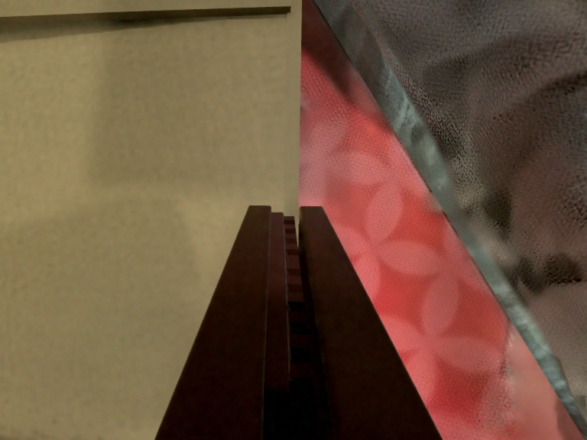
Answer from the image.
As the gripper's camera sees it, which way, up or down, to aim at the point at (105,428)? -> For the fingers to point right at the point at (105,428), the wrist-cam view says move down.
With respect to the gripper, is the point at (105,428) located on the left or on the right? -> To center on the point at (105,428), the arm must translate left.
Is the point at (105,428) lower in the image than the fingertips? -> Yes.
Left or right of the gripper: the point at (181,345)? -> From the hand's current position, the point at (181,345) is to the left.
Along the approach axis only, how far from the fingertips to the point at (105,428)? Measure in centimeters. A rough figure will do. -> The fingertips would draw even with the point at (105,428) after a forward move of 2 cm.
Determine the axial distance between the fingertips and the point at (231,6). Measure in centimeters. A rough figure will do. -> The gripper's remaining advance to be level with the point at (231,6) is 6 cm.
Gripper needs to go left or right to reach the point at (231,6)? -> The side of the gripper that the point at (231,6) is on is the left.
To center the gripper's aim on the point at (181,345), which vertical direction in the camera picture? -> In the wrist camera frame, the gripper points at the point at (181,345) by going down.
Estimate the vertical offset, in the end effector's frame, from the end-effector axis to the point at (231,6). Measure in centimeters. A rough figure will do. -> The up/down offset of the point at (231,6) from the tool axis, in the gripper frame, is 5 cm up.
